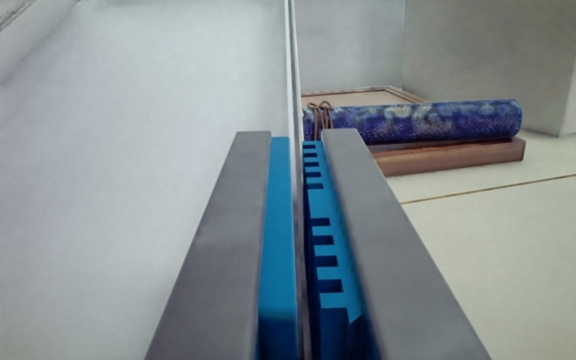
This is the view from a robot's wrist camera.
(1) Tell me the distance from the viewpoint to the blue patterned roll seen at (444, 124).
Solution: Approximately 17.3 in.
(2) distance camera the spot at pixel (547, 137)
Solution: Approximately 21.2 in.
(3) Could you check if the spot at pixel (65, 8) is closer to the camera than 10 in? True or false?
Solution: True.
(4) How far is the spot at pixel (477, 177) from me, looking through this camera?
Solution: Approximately 17.1 in.
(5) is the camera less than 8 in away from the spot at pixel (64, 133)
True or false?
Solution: True.
